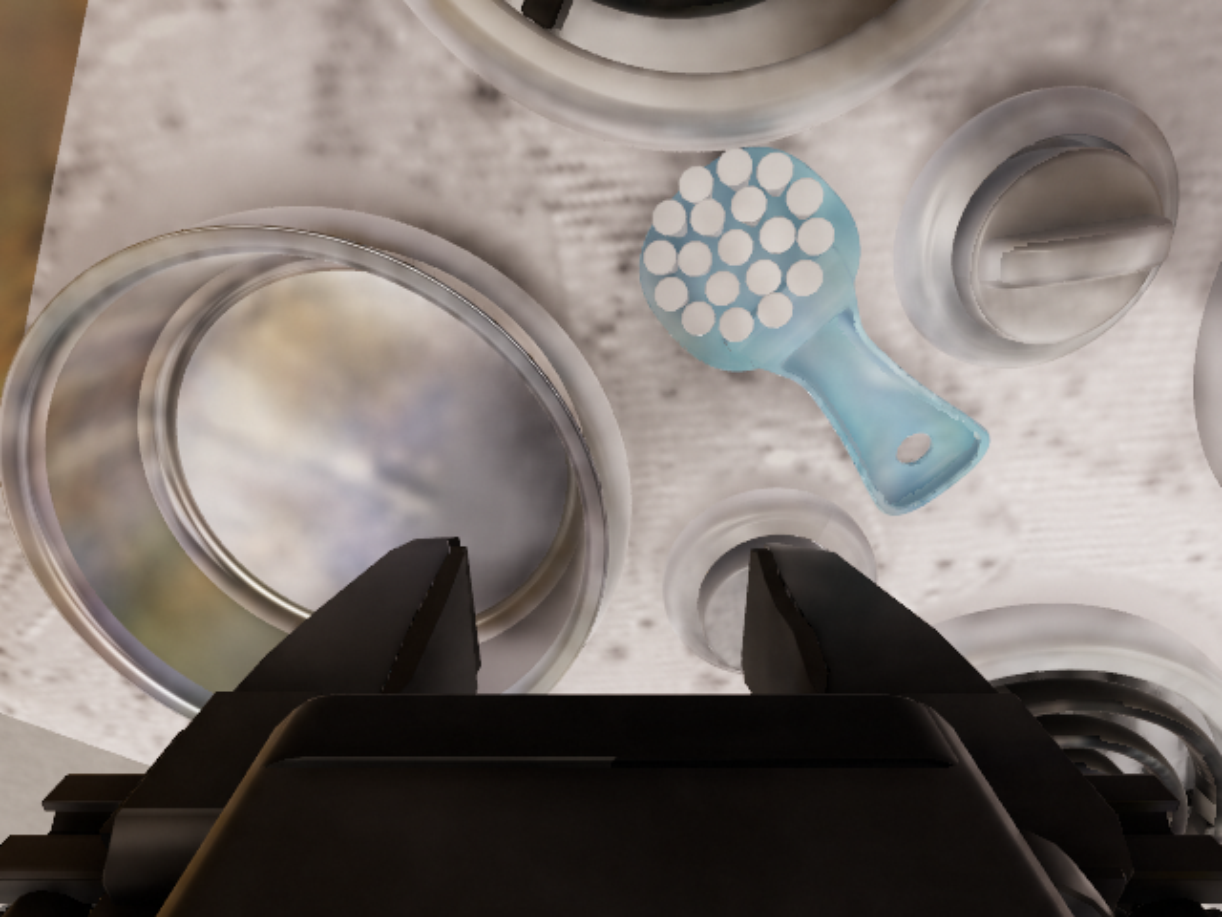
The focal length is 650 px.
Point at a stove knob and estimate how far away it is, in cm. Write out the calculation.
Pixel: (1100, 216)
Edges: (1015, 156), (1099, 325)
Apparent span = √((1099 − 1015)² + (325 − 156)²) = 189 px
Physical span ≈ 3.7 cm
Depth = focal length × physical span ÷ apparent span = 650 × 3.7 ÷ 189 = 12.7 cm
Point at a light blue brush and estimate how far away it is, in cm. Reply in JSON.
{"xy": [743, 245], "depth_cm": 10.9}
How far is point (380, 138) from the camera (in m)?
0.13
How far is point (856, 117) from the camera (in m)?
0.12
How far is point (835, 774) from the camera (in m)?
0.02
